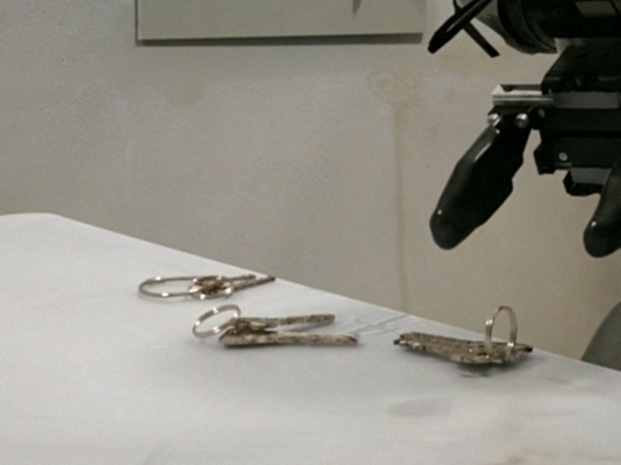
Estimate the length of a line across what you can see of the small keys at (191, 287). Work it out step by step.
True size: about 5.9 cm
Endpoints: (138, 289), (250, 286)
Apparent size = sqrt((250 - 138)^2 + (289 - 286)^2) = 112 px
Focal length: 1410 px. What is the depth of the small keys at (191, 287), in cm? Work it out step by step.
Distance from the camera = focal length * true size / apparent size = 1410 * 5.9 / 112 = 74.3 cm
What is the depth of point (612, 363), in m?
0.888
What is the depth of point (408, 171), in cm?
136.9
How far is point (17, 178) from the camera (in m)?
1.161
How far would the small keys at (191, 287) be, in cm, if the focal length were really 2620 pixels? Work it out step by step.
Distance from the camera = focal length * true size / apparent size = 2620 * 5.9 / 112 = 138.0 cm
